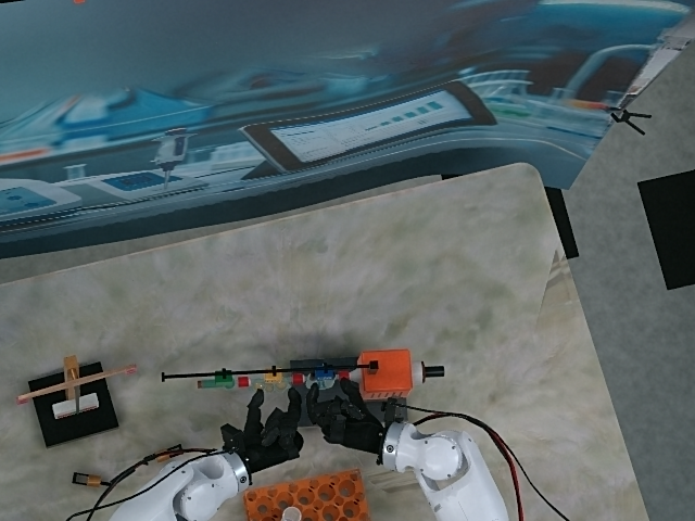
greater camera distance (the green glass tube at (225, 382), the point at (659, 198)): point at (659, 198)
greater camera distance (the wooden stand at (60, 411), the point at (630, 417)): point at (630, 417)
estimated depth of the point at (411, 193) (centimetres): 463
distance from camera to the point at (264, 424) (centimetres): 450
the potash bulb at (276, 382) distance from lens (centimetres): 439
